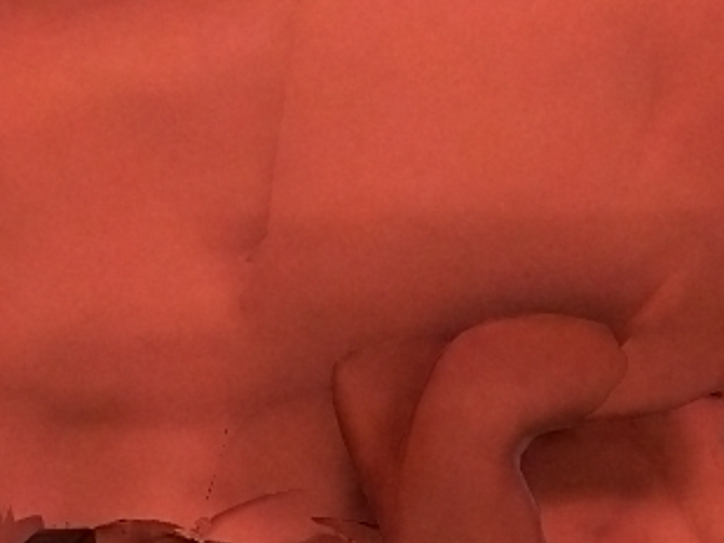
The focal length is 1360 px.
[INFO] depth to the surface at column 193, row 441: 7.7 inches
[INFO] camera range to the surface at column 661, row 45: 7.4 inches
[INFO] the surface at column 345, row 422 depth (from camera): 7.6 inches
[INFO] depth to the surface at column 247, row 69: 7.5 inches
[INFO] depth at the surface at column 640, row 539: 9.4 inches
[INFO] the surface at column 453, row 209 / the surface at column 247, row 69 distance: 1.4 inches
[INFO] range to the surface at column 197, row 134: 7.6 inches
